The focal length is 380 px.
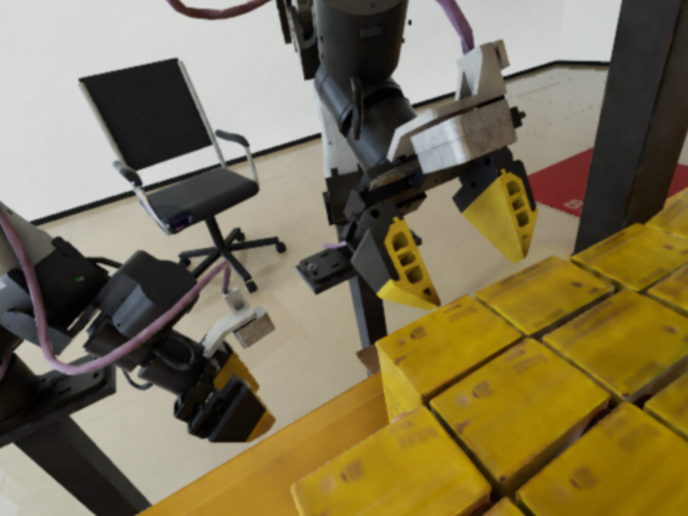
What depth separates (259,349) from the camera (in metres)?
1.405

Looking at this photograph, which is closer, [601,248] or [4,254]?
[601,248]

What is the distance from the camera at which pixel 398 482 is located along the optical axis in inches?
5.56

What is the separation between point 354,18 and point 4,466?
63.83 inches

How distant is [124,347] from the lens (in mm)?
285

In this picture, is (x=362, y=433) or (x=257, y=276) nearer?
(x=362, y=433)

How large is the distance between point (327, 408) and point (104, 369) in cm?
36.8

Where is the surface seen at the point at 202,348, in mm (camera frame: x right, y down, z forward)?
(-156, 99, 426)

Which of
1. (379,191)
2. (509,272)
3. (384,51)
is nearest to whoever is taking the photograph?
(384,51)

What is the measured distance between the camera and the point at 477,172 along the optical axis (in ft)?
0.905

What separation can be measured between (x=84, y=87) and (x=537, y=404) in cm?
188.6

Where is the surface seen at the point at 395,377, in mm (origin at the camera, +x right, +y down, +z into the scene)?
(26, 59, 189)

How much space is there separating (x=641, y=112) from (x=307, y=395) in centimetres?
112.4

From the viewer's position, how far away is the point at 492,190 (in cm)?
26.9

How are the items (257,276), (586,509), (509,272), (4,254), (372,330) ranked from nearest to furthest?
(586,509) < (4,254) < (372,330) < (509,272) < (257,276)

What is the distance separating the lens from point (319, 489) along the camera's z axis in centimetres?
14.5

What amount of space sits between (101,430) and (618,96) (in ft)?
5.002

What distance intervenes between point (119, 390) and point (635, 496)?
1.569 meters

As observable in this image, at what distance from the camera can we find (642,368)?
161 millimetres

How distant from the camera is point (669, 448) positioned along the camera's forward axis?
0.134 metres

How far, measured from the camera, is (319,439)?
0.273 metres

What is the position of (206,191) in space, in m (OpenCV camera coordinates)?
(-0.578, -0.284, 1.590)

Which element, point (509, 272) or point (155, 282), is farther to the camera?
point (509, 272)
